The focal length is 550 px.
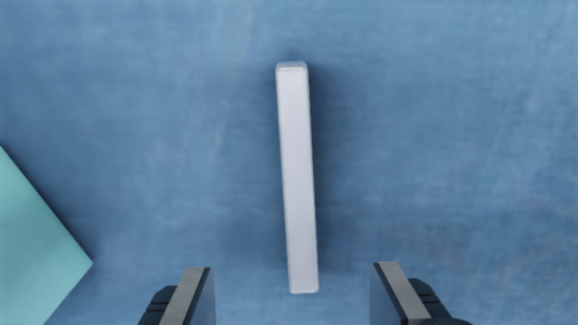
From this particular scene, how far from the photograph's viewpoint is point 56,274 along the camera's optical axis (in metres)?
0.225

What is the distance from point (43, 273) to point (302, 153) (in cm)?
11.2

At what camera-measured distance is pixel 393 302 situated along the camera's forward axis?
0.125 meters

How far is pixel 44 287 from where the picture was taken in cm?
21.4

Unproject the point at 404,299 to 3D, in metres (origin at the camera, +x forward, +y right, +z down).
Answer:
(0.126, 0.026, 0.031)

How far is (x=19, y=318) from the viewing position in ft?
0.633

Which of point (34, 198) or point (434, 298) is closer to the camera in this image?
point (434, 298)

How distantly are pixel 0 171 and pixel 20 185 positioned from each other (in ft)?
0.035

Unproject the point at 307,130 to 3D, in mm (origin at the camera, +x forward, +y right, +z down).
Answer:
(213, 7, -12)

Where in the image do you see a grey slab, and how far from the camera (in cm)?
[296,199], 21.9 cm

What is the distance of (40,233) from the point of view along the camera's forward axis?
231 mm

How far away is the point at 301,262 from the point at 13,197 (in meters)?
0.121

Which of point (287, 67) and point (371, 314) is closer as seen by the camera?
point (371, 314)

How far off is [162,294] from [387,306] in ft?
0.186

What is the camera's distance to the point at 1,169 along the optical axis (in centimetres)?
23.2

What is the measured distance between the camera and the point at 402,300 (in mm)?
125

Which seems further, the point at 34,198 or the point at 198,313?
the point at 34,198

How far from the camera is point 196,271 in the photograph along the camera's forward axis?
14.6 centimetres
